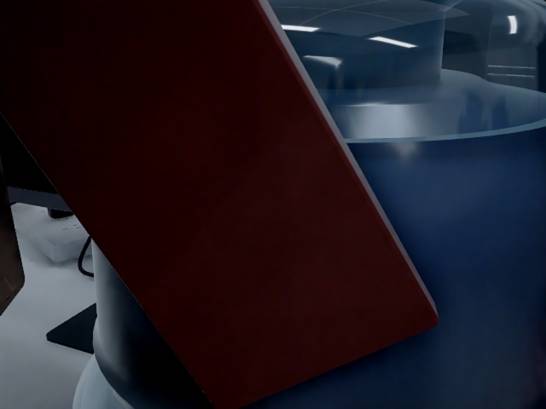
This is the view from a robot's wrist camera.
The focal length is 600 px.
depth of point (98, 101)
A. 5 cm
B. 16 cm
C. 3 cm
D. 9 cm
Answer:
A.
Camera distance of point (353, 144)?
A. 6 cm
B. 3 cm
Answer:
A.
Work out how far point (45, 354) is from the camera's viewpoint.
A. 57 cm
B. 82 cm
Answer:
A.
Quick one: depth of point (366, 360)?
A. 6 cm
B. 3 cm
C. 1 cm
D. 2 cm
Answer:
A.
